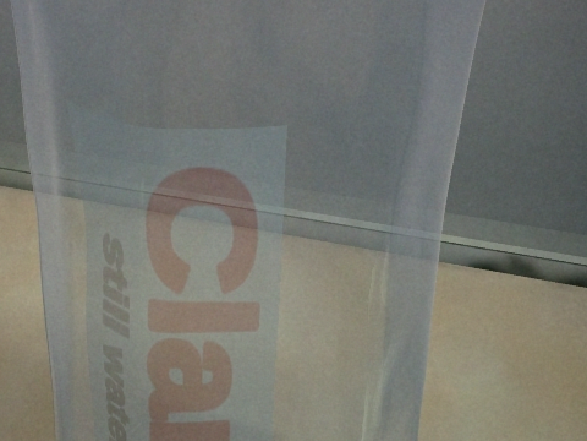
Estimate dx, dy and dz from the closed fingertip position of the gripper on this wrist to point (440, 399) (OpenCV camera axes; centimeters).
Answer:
(3.0, 2.3, 6.4)

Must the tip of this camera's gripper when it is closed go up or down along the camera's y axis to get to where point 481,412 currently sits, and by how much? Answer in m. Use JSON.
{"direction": "down", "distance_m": 0.025}

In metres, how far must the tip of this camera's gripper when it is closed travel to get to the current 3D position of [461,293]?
0.096

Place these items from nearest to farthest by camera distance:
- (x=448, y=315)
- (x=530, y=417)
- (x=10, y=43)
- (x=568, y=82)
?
(x=530, y=417) < (x=448, y=315) < (x=568, y=82) < (x=10, y=43)

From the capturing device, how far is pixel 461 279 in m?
0.188

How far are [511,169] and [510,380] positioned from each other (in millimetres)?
108

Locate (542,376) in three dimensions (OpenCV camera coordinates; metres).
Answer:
(0.049, 0.031, 0.167)

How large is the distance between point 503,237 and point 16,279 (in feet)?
0.474

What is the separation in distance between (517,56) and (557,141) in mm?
30

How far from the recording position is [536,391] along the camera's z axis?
0.164 metres

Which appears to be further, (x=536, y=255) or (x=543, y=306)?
(x=536, y=255)

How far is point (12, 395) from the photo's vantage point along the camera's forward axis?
0.507ft

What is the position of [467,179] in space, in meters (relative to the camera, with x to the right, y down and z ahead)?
(0.055, -0.013, 0.265)

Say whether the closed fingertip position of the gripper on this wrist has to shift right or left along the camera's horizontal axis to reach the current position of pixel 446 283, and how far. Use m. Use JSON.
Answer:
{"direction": "right", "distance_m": 0.036}

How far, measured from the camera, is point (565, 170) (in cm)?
25.7

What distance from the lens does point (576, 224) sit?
0.268m

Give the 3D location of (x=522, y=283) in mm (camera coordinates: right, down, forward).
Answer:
(51, 14, 188)

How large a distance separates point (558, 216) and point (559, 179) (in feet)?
0.046

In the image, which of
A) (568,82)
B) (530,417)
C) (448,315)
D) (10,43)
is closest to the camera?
(530,417)

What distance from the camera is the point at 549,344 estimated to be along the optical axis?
174 millimetres

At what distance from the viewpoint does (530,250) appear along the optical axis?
0.823ft

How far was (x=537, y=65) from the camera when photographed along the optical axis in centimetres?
23.8

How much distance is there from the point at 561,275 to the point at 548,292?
0.024 metres

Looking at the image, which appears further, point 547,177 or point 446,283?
point 547,177

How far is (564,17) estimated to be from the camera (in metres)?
0.229

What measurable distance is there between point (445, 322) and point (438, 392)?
0.064ft

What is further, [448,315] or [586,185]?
[586,185]
